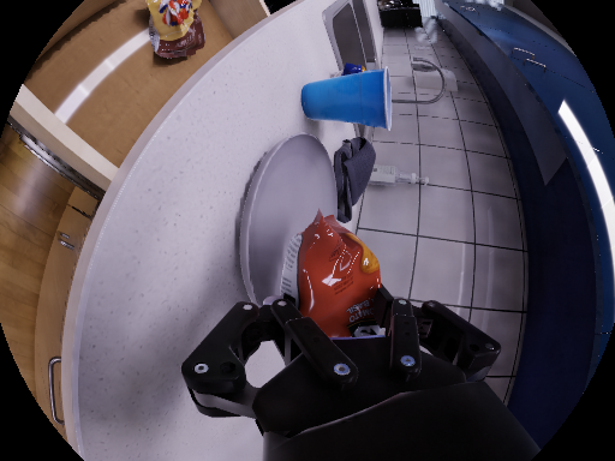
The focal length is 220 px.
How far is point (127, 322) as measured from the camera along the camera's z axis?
102 mm

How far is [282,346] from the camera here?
10.8cm

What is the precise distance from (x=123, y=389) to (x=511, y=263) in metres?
0.88

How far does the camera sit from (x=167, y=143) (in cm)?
11.9

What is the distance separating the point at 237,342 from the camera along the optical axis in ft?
0.28

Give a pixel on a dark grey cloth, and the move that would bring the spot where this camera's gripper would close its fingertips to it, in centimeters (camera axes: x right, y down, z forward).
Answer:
(365, 151), offset (11.0, -21.7, 28.6)

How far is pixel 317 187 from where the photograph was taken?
0.36m

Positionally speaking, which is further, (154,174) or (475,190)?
(475,190)

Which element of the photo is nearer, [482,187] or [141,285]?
[141,285]

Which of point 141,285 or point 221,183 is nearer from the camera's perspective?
point 141,285

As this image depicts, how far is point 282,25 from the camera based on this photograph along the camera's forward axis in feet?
0.64

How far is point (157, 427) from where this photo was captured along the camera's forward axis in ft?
0.34

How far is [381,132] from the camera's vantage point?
33.73 inches

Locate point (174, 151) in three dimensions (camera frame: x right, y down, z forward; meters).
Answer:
(-0.091, -0.054, 0.126)

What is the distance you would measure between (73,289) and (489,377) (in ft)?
2.74

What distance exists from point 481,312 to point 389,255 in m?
0.35

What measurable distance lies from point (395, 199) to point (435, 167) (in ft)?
0.72

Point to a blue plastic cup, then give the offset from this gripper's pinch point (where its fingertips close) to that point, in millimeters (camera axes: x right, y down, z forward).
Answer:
(346, 95), offset (30, -212, 70)

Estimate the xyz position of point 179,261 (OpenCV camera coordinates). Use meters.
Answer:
(-0.094, 0.023, 0.143)
